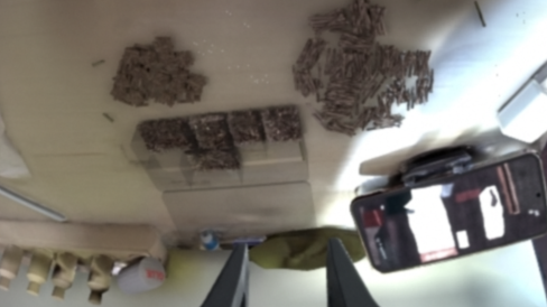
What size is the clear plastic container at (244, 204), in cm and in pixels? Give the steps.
Physical size ≈ 12.2 cm
Edges: (155, 187), (308, 169)
Size in the image = sqrt((308 - 155)^2 + (187 - 169)^2) = 154 px
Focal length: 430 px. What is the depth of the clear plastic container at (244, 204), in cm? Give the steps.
Distance = focal length * physical size / size in the image = 430 * 12.2 / 154 = 34.1 cm
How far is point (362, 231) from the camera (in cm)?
34.0
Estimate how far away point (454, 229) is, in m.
0.315
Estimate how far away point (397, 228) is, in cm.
32.9
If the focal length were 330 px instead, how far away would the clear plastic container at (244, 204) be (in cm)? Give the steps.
Distance = focal length * physical size / size in the image = 330 * 12.2 / 154 = 26.1 cm
